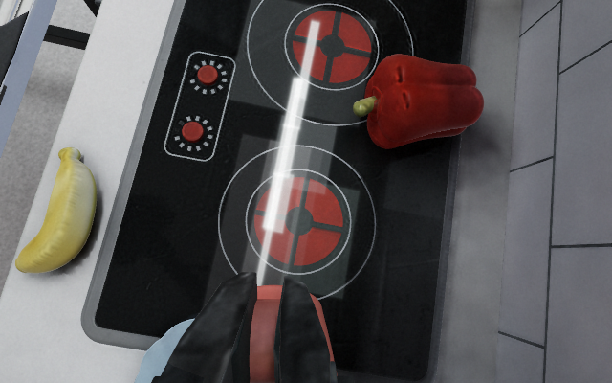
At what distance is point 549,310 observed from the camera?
0.570 feet

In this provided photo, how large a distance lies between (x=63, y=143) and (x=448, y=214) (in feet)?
0.751

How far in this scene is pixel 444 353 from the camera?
0.662 ft

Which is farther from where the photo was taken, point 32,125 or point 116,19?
point 32,125

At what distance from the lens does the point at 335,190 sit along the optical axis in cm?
20.8

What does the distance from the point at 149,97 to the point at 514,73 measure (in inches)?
9.40

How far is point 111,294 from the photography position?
0.186m

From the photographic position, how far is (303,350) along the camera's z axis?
8.6cm

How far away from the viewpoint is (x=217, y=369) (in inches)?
3.20

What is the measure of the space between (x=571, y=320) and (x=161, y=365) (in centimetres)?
19.8

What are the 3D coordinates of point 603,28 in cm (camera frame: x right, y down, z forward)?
(14.9, -8.1, 17.5)

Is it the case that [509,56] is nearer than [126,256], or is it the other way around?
[126,256]

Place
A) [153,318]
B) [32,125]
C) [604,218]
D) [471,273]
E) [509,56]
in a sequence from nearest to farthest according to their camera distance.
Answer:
[604,218] → [153,318] → [471,273] → [509,56] → [32,125]

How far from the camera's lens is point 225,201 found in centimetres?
20.0

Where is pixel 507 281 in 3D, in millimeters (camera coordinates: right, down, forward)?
(119, 54, 208)

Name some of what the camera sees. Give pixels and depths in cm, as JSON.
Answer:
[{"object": "red bell pepper", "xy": [428, 102], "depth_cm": 17.5}, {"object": "yellow banana", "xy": [78, 180], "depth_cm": 18.1}]

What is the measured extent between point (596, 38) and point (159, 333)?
27.2 centimetres

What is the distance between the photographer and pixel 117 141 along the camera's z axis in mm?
204
